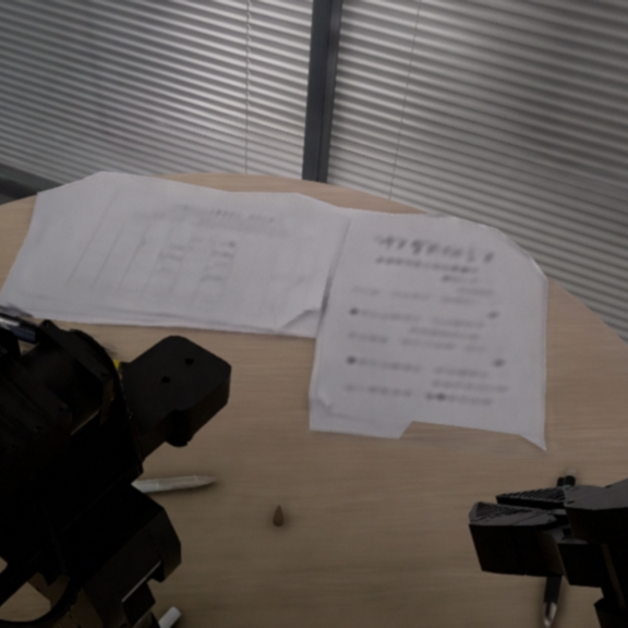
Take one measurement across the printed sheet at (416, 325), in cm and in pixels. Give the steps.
Physical size ≈ 22.1 cm
Edge pixels: (322, 319), (546, 335)
Size in the image = √((546 - 322)² + (335 - 319)²) = 225 px
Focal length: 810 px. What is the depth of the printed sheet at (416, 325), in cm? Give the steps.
Depth = focal length × physical size / size in the image = 810 × 22.1 / 225 = 79.6 cm
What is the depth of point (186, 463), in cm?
66.3
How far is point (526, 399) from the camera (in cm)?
73.9
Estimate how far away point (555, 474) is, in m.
0.68
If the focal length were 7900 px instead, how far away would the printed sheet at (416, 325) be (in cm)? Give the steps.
Depth = focal length × physical size / size in the image = 7900 × 22.1 / 225 = 776.0 cm
